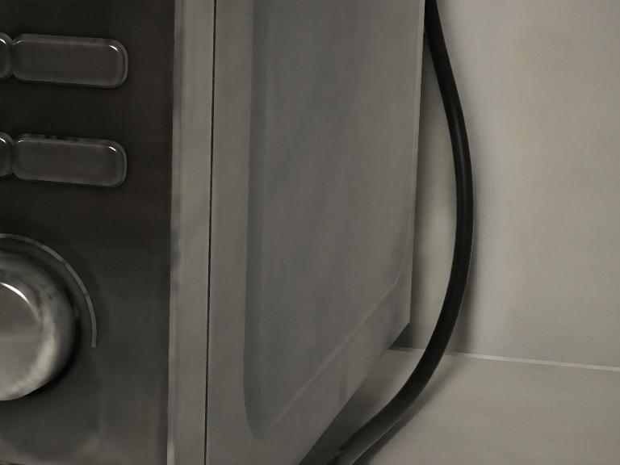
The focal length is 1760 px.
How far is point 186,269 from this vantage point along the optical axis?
0.392 meters

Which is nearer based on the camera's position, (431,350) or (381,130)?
(381,130)

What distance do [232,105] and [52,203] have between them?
53 millimetres

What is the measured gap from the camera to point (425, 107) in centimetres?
69.2

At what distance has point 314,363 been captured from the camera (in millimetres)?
513

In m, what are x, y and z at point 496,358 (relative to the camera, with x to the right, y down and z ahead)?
(0.075, 0.050, 0.705)

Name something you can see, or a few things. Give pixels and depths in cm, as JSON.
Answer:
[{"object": "black power cable", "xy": [464, 226], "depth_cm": 66.9}]

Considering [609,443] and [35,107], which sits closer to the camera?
[35,107]

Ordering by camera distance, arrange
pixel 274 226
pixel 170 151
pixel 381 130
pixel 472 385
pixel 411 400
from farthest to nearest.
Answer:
pixel 472 385
pixel 411 400
pixel 381 130
pixel 274 226
pixel 170 151

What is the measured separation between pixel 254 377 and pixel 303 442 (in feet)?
0.232

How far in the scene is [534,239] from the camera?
693 mm

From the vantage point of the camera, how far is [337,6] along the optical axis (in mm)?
503

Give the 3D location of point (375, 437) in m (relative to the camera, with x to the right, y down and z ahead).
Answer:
(0.022, 0.067, 0.581)

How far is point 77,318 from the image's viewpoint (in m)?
0.393

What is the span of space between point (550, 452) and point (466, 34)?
0.174 meters

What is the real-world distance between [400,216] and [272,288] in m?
0.171

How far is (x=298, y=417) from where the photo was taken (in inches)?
19.99

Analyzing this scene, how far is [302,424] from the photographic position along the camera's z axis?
1.684ft
